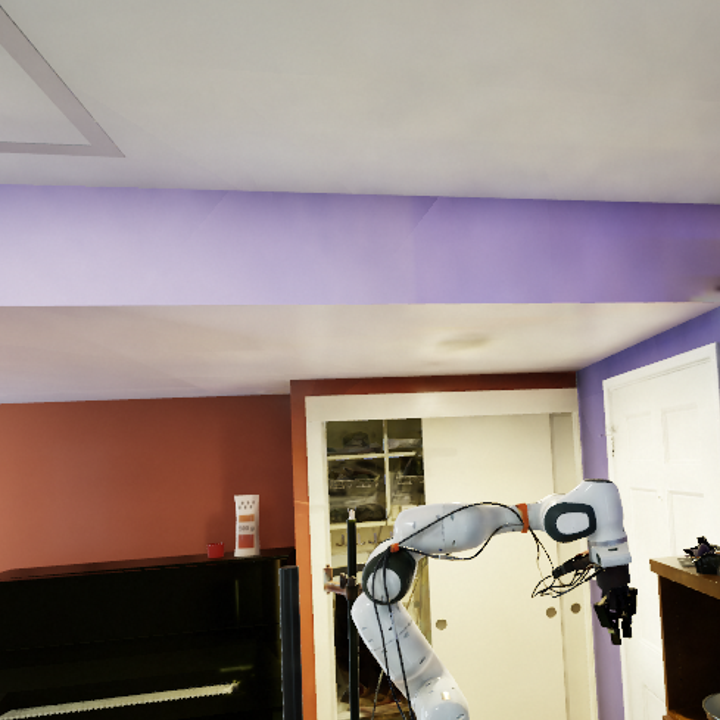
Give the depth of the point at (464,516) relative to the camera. 4.3 feet
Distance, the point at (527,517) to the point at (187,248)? 3.8 feet
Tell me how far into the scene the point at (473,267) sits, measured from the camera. 6.0 feet
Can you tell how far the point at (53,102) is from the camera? 4.9 feet
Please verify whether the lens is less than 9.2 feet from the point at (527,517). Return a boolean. True
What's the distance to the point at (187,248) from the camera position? 6.1 feet
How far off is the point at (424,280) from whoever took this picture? 6.0 feet
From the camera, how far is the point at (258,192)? 6.2 feet
